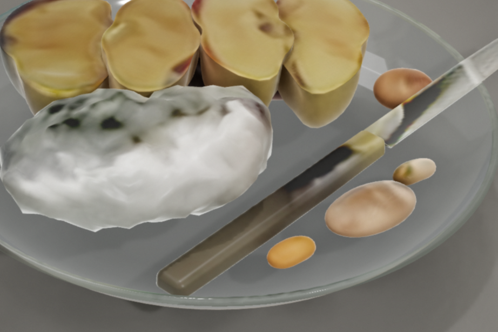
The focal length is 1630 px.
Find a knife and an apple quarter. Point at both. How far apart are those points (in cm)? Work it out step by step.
Knife: at (207, 258), depth ≈ 55.7 cm
Apple quarter: at (317, 70), depth ≈ 61.1 cm
Difference in the image plane ≈ 7.8 cm
Depth difference = 61.1 - 55.7 = 5.4 cm
Total distance = √(difference in the image plane² + depth difference²) = √(7.8² + 5.4²) = 9.5 cm
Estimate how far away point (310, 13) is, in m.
0.64
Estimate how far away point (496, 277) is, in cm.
58.8
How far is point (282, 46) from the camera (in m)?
0.62
